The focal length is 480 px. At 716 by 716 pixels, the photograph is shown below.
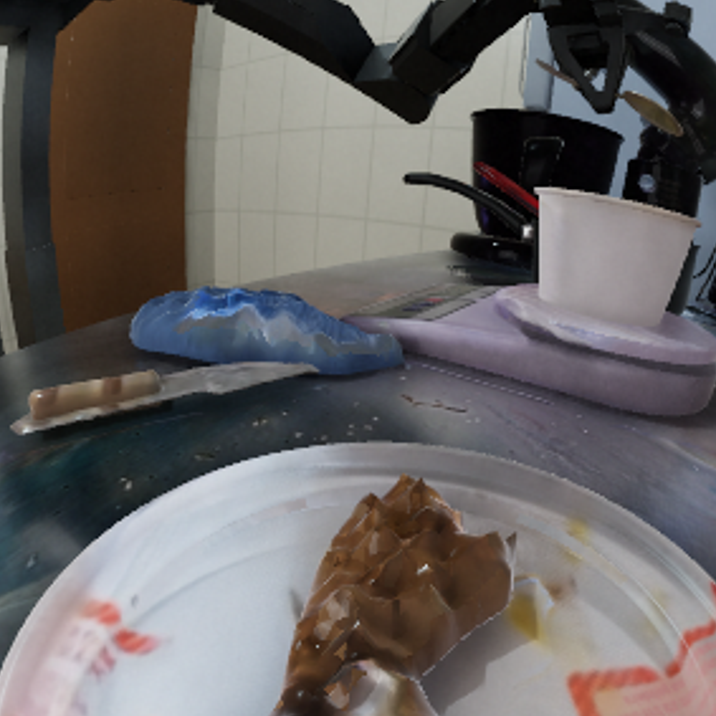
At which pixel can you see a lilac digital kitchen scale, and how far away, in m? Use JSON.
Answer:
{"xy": [509, 330], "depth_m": 0.237}

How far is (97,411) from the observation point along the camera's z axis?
0.570 feet

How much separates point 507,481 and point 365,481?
43mm

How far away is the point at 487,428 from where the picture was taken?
188mm

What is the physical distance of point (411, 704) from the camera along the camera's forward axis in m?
0.057

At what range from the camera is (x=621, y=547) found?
0.358 feet

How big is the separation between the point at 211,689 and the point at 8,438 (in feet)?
0.495

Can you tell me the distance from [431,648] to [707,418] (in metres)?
0.227

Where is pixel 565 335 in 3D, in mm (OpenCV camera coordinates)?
(98, -13, 215)

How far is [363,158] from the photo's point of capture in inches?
77.15

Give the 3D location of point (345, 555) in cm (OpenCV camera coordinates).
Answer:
(-0.3, 4.0, 9.2)

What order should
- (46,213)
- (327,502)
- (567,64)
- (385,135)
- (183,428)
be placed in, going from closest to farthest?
(327,502) < (183,428) < (567,64) < (46,213) < (385,135)

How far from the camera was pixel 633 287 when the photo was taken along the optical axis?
22.2 centimetres

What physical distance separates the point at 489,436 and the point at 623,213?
135 mm

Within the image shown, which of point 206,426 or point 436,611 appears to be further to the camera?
point 206,426

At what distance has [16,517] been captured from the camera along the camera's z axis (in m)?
0.120

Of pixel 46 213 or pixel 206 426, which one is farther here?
pixel 46 213

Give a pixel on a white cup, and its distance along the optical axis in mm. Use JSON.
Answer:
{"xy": [616, 256], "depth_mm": 219}

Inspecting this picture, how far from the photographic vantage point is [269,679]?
0.078 m

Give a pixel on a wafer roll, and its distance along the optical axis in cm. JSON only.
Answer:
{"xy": [49, 413], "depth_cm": 16.6}

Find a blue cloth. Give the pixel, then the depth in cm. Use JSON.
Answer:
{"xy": [206, 325], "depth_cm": 22.9}
